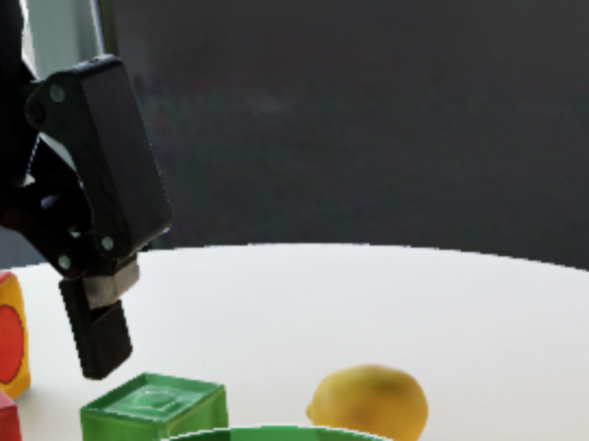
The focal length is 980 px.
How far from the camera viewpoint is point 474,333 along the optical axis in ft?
2.33

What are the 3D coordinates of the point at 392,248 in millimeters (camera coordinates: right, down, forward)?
(97, 29, 972)

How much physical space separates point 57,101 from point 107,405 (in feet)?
0.81

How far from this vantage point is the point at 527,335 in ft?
2.29

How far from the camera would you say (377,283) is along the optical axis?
85.5 cm

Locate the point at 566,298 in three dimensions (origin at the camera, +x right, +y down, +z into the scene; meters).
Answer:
(0.213, 0.062, 0.773)

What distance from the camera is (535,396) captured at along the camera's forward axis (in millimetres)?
591

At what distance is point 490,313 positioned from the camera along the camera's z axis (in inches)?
29.54

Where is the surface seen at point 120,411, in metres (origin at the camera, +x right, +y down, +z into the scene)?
(-0.087, 0.096, 0.488)

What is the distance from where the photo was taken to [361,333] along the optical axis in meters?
0.73

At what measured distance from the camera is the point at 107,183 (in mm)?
290

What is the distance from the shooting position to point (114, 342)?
0.33m

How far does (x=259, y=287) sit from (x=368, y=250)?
148 mm

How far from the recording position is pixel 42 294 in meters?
0.91
